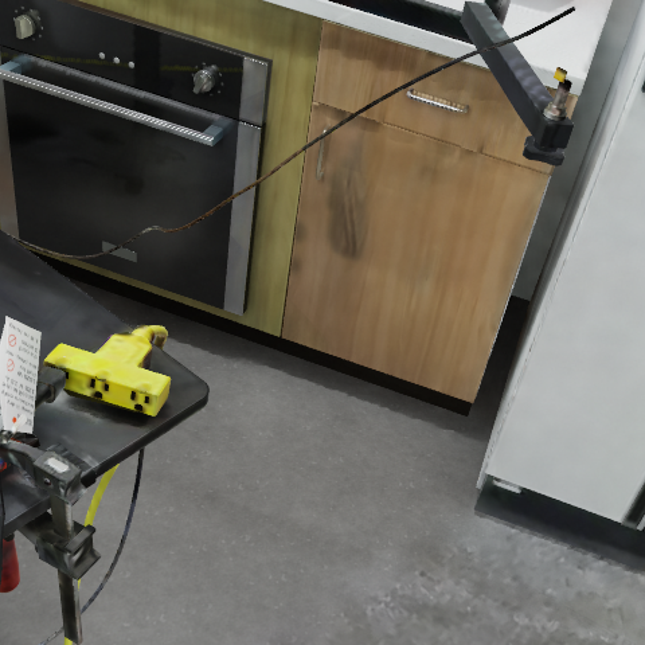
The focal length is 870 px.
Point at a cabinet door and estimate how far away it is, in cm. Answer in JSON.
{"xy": [448, 225], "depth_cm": 165.1}
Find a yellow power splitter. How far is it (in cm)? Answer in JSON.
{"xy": [128, 367], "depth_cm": 79.2}
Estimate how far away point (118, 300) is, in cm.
211.6
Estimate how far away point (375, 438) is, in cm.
191.9
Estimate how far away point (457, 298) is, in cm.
174.2
